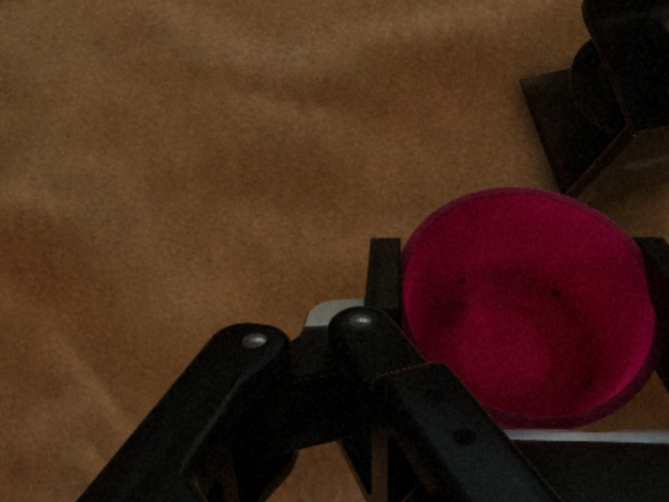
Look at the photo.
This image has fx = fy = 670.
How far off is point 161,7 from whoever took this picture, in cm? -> 30.4 centimetres
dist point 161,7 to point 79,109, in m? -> 0.060 metres
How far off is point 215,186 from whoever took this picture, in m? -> 0.276 metres
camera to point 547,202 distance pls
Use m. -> 0.159 metres
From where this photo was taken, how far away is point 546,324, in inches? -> 6.9 inches
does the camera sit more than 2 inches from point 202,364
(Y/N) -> Y
